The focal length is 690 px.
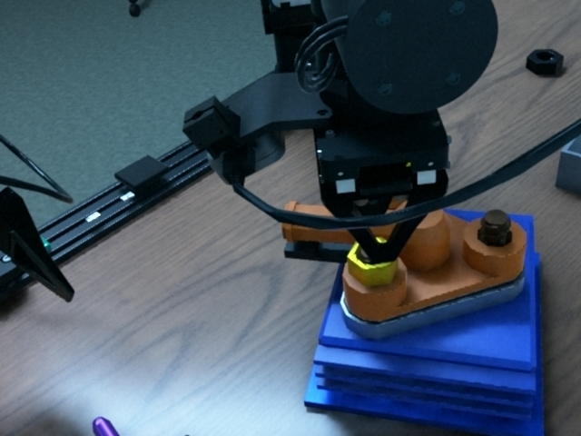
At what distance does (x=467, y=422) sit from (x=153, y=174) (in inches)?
15.72

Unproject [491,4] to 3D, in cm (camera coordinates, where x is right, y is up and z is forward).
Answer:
(7.1, 7.5, 24.2)

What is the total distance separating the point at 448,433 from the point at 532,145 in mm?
368

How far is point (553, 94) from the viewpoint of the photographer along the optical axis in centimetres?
80.3

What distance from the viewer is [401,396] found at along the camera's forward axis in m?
0.478

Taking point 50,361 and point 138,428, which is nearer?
point 138,428

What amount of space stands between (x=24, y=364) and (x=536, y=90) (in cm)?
62.7

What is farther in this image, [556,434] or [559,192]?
[559,192]

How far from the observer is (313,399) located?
0.503 meters

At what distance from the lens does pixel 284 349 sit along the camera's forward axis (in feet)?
1.810

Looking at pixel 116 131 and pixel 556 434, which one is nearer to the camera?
pixel 556 434

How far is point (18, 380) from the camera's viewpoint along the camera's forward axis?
55.6 centimetres

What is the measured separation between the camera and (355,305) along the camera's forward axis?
1.523 feet

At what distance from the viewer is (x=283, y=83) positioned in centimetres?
38.6

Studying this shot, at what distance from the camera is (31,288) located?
638mm

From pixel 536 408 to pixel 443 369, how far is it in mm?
79

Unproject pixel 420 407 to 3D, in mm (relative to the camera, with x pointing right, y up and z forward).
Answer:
(92, -134, 488)
